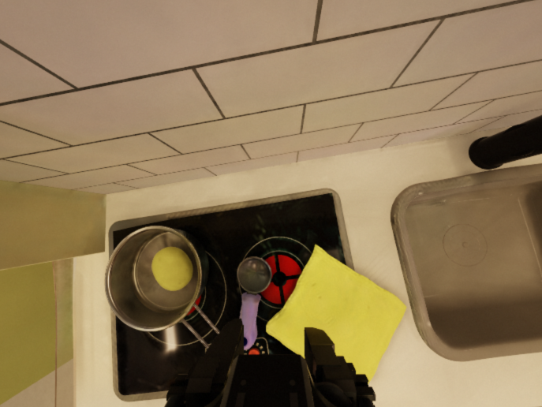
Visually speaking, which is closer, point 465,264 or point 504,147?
point 504,147

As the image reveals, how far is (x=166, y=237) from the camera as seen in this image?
0.215 metres

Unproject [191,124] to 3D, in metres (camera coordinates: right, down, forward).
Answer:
(-0.048, -0.048, 0.111)

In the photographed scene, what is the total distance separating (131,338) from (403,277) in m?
0.307

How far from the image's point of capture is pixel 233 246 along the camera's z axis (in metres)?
0.207

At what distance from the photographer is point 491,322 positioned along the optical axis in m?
0.196

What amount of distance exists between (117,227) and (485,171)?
0.424 metres

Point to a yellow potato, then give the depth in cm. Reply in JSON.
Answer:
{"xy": [167, 263], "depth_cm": 17.7}

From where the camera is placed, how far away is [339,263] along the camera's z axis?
0.186 meters

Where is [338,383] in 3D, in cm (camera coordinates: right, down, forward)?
(3.1, 8.4, 8.4)

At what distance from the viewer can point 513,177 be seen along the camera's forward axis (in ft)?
0.601

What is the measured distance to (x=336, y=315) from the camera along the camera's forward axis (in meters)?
0.184

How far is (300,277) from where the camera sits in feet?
0.618

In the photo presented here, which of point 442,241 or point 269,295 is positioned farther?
point 442,241

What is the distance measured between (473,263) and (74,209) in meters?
0.497

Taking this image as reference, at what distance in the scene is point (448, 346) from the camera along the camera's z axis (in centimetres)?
17.6

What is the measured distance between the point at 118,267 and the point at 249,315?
14.6 centimetres

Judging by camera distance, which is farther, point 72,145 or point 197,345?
point 197,345
